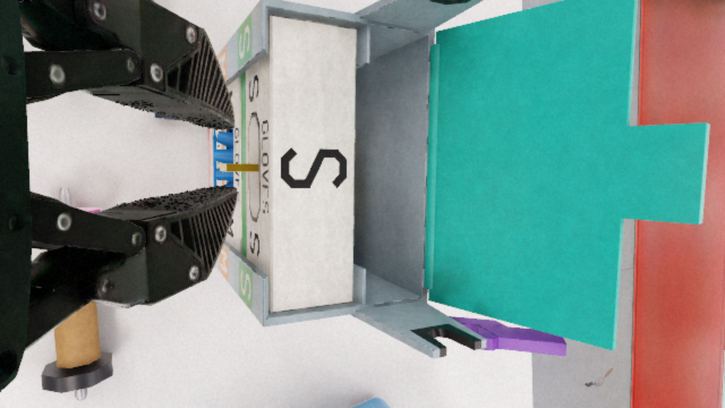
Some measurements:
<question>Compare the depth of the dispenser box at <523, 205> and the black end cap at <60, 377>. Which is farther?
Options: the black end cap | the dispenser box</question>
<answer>the black end cap</answer>
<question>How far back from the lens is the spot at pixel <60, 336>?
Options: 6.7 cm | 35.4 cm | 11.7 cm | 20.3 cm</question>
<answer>35.4 cm</answer>
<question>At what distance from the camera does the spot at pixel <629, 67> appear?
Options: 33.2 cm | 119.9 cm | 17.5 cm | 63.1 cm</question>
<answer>17.5 cm</answer>
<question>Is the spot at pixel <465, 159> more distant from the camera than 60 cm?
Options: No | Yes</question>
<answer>No</answer>
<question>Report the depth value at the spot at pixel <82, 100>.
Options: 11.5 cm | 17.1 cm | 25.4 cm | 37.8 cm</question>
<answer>37.8 cm</answer>
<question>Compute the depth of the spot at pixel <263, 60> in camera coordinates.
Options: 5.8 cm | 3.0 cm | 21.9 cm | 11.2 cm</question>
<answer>21.9 cm</answer>
